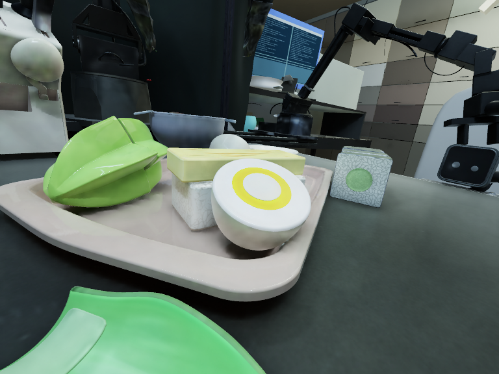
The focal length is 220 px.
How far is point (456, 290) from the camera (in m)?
0.08
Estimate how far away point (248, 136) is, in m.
0.58
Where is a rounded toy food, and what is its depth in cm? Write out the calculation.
Pixel: (265, 209)
Edge pixels: (211, 204), (311, 204)
Span in the image = 311 - 211 = 100 px
Physical span ≈ 3.7 cm
Distance = focal length × physical span / span in the image = 220 × 3.7 / 100 = 8.1 cm
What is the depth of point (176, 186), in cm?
11.7
